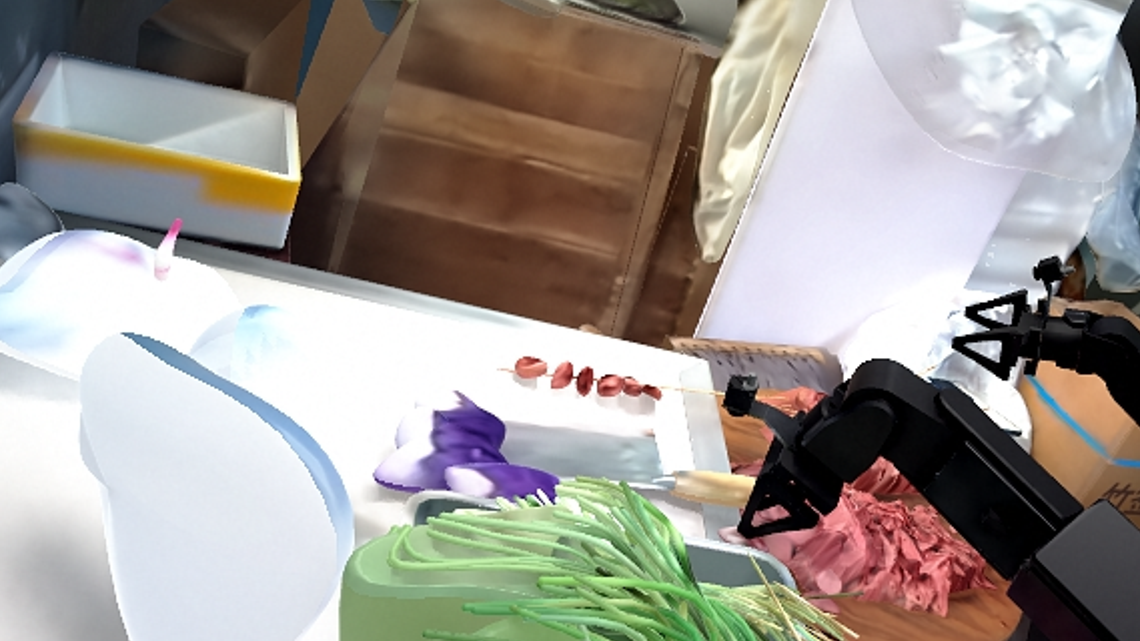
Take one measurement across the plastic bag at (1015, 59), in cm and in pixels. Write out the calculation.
Physical size ≈ 22.0 cm
Opposite edges: (951, 27), (1081, 92)
Size in pixels = √((1081 - 951)² + (92 - 27)²) = 145 px
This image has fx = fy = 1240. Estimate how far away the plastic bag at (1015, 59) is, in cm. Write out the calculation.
Distance from the camera = focal length · physical size / size in pixels = 1240 · 22.0 / 145 = 188.1 cm
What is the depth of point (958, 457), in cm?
102.8
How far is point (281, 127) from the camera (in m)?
1.882
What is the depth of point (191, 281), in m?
1.160
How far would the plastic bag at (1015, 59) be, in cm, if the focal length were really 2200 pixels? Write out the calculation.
Distance from the camera = focal length · physical size / size in pixels = 2200 · 22.0 / 145 = 333.8 cm
